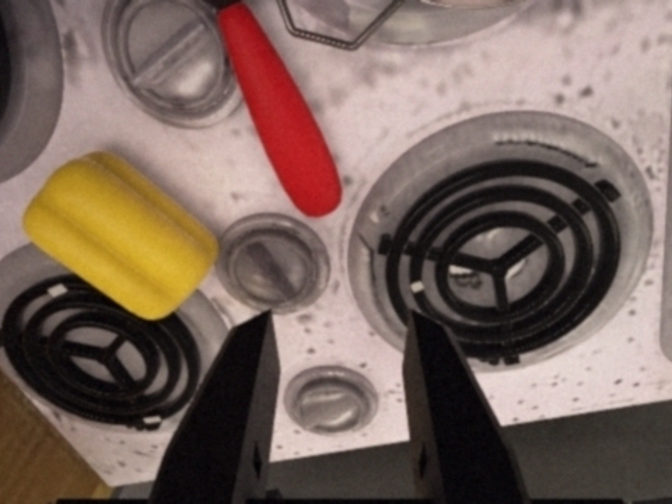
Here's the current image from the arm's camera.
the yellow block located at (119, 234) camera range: 6.1 inches
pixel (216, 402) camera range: 3.1 inches
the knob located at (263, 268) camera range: 7.3 inches
